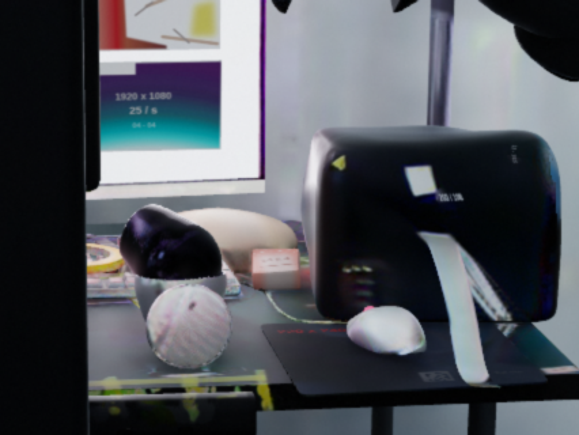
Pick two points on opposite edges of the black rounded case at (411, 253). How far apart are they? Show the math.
True size ~ 25.4 cm
Endpoints: (307, 248), (559, 261)
Size in the image = sqrt((559 - 307)**2 + (261 - 248)**2) = 252 px
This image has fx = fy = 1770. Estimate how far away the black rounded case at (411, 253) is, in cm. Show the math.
Distance from the camera = focal length * true size / size in the image = 1770 * 25.4 / 252 = 178.4 cm
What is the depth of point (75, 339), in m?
1.059
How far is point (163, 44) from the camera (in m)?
1.965
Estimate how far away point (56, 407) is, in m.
1.064
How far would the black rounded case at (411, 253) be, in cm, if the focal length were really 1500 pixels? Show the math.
Distance from the camera = focal length * true size / size in the image = 1500 * 25.4 / 252 = 151.2 cm
